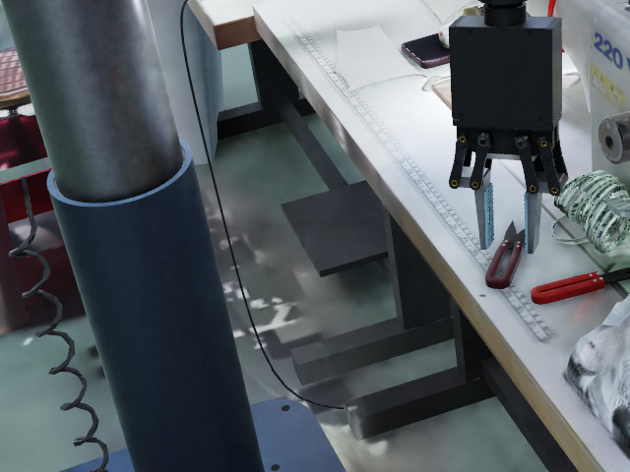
The dark red thread snips @ column 502, row 253 lies at roughly 3.9 ft from the camera.
Looking through the camera, the black smartphone @ column 430, row 52 is about 5.1 ft away.
Along the camera's viewing axis, the white fabric panel @ column 383, row 63 is 5.2 ft out.
